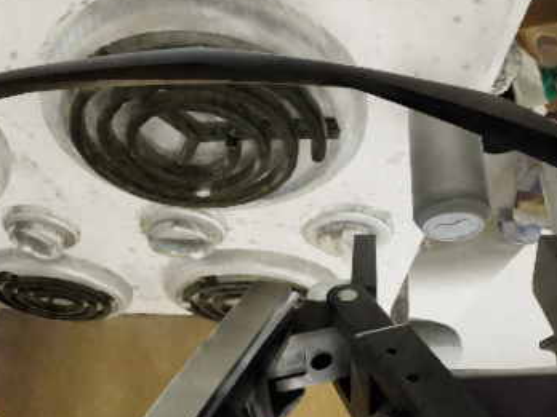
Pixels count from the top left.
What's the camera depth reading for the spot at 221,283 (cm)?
34.2 centimetres.
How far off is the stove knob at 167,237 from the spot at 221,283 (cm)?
6.3 centimetres.
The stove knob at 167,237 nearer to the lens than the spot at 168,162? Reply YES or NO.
NO.
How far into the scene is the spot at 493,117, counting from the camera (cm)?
4.0 centimetres.
